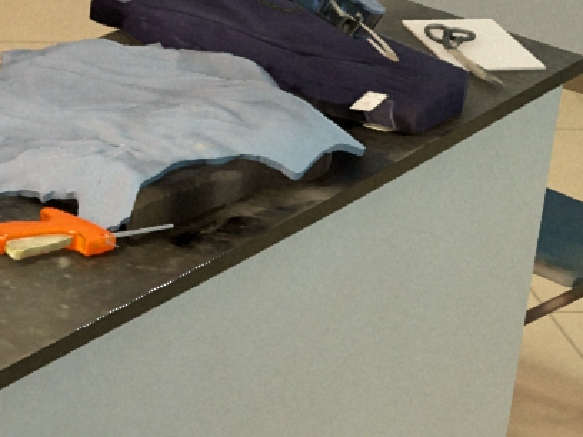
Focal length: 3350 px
Input: How far away from the viewer does the orange tagging gun at <77, 234> sit? Use cm. Number only.
Output: 393
Input: What's the straight distance from the orange tagging gun at <77, 234> over to the light blue garment at <126, 130>? Use cm. Number only.
Output: 32
Input: What's the length of the vector from pixel <475, 32> to pixel <103, 232>? Use cm. Number only.
Output: 105
